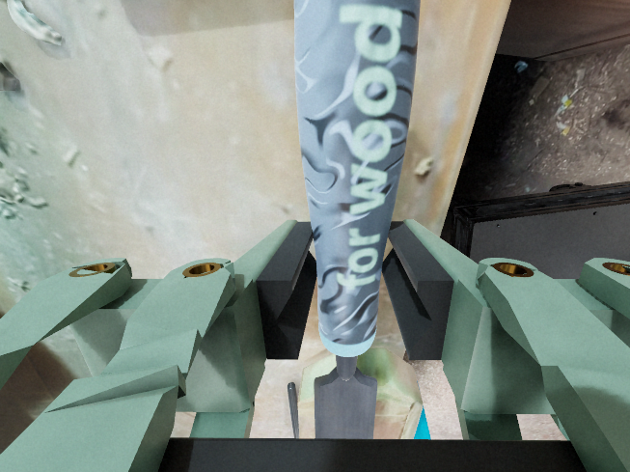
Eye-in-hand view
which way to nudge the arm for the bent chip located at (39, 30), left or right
I'm going with left.
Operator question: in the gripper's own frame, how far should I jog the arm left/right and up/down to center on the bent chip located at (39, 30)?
The gripper should go 0.129 meters to the left and 0.084 meters up.
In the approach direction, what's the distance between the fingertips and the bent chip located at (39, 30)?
Approx. 0.032 meters.
